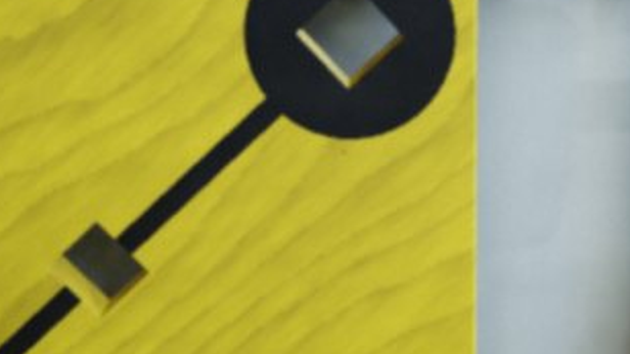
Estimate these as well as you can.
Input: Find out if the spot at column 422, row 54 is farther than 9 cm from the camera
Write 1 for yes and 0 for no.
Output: 1
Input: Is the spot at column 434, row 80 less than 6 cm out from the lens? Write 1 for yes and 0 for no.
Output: 0
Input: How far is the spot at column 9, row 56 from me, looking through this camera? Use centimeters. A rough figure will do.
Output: 13 cm
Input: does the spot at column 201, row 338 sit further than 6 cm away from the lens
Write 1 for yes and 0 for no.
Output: 1
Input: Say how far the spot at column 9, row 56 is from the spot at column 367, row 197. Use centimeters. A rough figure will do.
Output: 4 cm
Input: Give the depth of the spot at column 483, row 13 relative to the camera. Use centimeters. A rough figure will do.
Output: 15 cm
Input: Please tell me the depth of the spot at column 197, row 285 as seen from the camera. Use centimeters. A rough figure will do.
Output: 14 cm
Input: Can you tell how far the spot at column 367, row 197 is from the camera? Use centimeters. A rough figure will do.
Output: 14 cm
